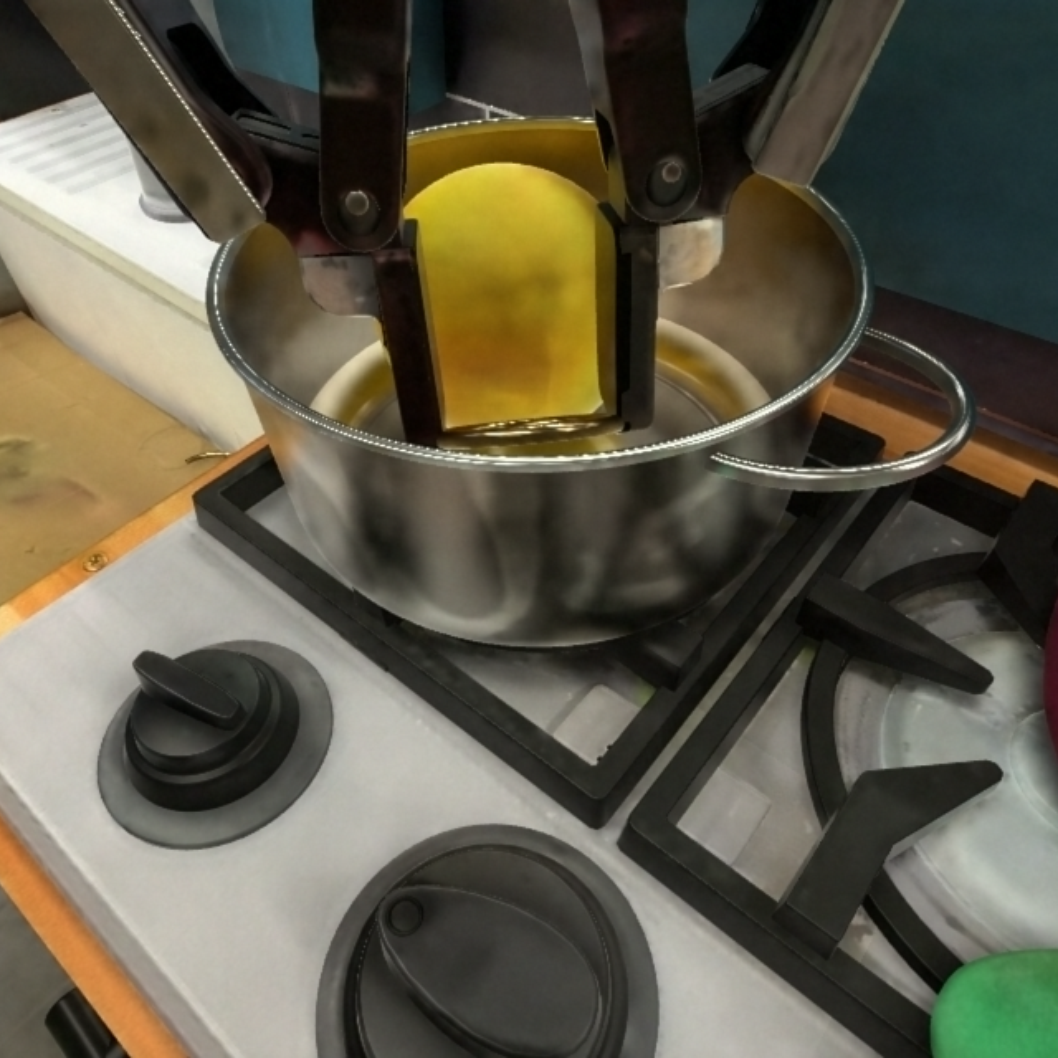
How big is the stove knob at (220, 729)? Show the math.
Physical span ~ 3.5 cm
Edges: (126, 729), (298, 729)
Span in the image = 298 - 126 = 172 px
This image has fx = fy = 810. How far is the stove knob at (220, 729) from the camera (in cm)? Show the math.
Depth = focal length * physical span / span in the image = 810 * 3.5 / 172 = 16.5 cm
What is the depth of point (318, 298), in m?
0.134
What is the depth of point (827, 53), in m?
0.112
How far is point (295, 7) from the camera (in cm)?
31.3
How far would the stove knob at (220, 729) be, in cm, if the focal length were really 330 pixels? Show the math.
Depth = focal length * physical span / span in the image = 330 * 3.5 / 172 = 6.7 cm
